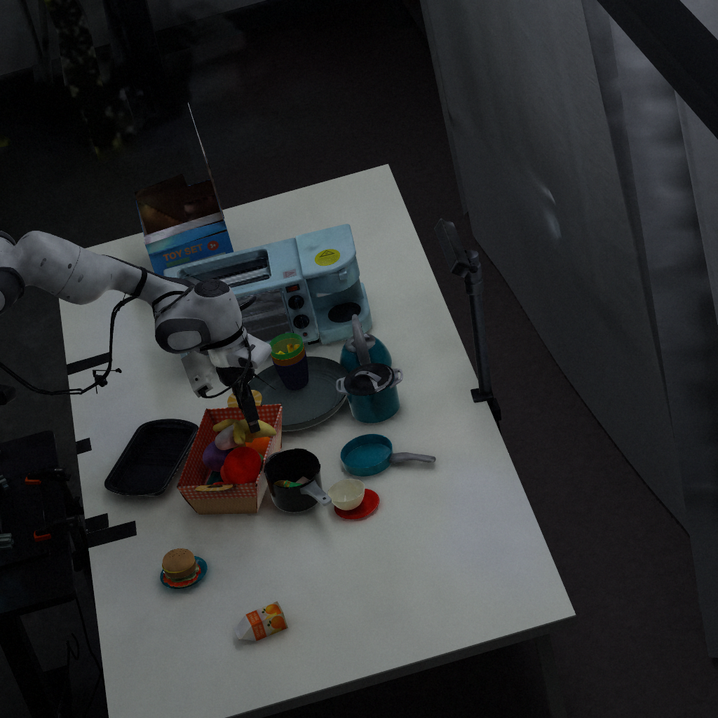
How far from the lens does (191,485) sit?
4.248 meters

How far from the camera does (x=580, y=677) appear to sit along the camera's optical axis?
4.733 m

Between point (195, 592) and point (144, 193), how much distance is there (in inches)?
53.72

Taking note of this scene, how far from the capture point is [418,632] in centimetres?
384.0

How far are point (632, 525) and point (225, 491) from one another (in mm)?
1364

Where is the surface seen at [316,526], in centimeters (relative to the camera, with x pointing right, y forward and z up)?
(-8.8, 415.4, -34.9)

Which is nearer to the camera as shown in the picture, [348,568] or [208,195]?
[348,568]

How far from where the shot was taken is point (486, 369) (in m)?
4.343

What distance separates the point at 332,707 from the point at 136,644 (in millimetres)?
966

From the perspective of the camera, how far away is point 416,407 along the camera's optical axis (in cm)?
441.2

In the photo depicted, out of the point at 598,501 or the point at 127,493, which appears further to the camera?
the point at 598,501

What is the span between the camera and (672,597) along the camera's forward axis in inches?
192.34

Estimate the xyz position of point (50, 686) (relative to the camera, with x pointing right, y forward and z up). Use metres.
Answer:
(-0.766, 4.967, -0.813)

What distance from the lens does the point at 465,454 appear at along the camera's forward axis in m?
4.245

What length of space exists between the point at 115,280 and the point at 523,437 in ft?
5.790

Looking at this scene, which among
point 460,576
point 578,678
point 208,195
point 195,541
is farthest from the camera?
point 208,195

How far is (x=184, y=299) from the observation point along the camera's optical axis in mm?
4050
